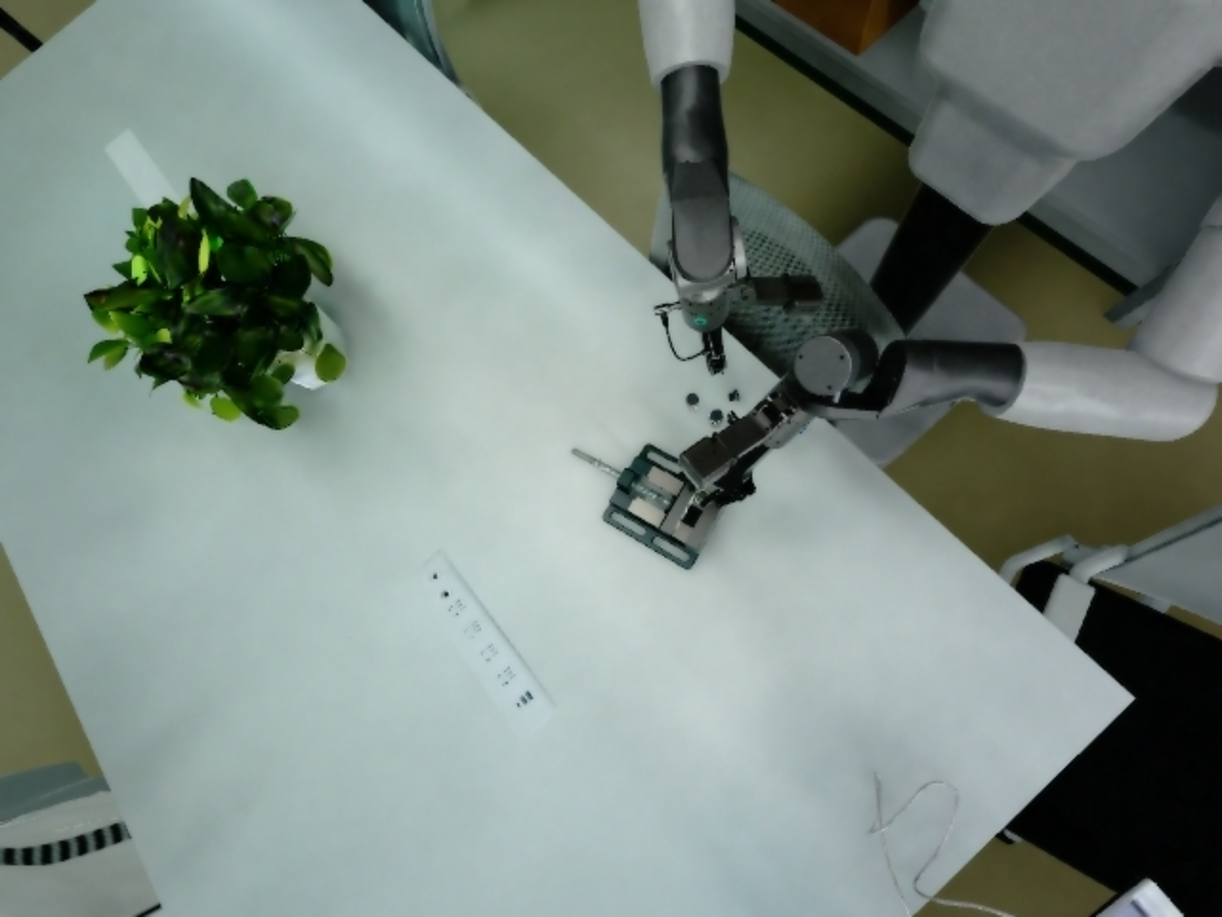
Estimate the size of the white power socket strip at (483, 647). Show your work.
Physical size ≈ 30.1 cm
Opposite edges: (422, 563), (541, 725)
Apparent size = sqrt((541 - 422)^2 + (725 - 563)^2) = 201 px
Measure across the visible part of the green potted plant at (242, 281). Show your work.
Physical size ≈ 32.7 cm
Opposite edges: (183, 387), (288, 201)
Apparent size = sqrt((288 - 183)^2 + (387 - 201)^2) = 214 px
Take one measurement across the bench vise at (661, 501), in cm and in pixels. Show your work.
Physical size ≈ 25.0 cm
Opposite edges: (571, 448), (712, 532)
Apparent size = sqrt((712 - 571)^2 + (532 - 448)^2) = 164 px
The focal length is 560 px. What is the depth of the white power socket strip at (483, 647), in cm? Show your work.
Distance from the camera = focal length * physical size / apparent size = 560 * 30.1 / 201 = 83.9 cm
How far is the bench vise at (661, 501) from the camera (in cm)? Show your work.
Distance from the camera = focal length * physical size / apparent size = 560 * 25.0 / 164 = 85.4 cm
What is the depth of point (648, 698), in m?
0.778
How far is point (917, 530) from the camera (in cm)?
77.3
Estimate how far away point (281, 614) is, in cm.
89.7
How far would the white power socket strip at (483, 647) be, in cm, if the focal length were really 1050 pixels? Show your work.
Distance from the camera = focal length * physical size / apparent size = 1050 * 30.1 / 201 = 157.2 cm
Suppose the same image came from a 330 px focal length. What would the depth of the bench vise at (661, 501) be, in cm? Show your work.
Distance from the camera = focal length * physical size / apparent size = 330 * 25.0 / 164 = 50.3 cm
